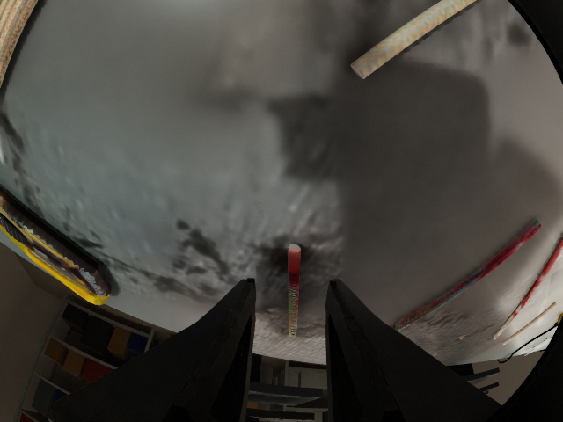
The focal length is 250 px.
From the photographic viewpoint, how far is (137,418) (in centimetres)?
2.6

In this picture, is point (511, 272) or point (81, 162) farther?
point (511, 272)

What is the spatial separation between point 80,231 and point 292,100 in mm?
122

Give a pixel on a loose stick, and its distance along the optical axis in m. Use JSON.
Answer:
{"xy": [418, 28], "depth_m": 0.043}

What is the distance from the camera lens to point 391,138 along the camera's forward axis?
0.07 m

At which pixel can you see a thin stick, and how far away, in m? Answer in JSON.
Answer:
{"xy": [294, 301], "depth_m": 0.115}

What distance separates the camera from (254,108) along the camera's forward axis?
65 mm

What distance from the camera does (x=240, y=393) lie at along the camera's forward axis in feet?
0.22

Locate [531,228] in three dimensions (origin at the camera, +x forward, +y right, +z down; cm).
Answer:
(8.2, 12.6, 0.9)

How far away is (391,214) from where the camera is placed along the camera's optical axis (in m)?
0.09

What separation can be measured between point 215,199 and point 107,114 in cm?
4.8

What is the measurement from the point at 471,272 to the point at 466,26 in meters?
0.12

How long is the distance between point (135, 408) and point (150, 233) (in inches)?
3.20

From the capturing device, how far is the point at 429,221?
8.7cm

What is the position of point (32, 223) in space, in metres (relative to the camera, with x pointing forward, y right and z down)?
(0.093, -0.141, 0.007)

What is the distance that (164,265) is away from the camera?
4.44 inches

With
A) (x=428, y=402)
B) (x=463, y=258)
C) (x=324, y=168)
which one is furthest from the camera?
(x=463, y=258)

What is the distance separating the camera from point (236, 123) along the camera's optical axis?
0.07 meters

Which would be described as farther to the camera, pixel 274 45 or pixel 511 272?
pixel 511 272

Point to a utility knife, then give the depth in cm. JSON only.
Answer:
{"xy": [66, 255], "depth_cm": 10.2}
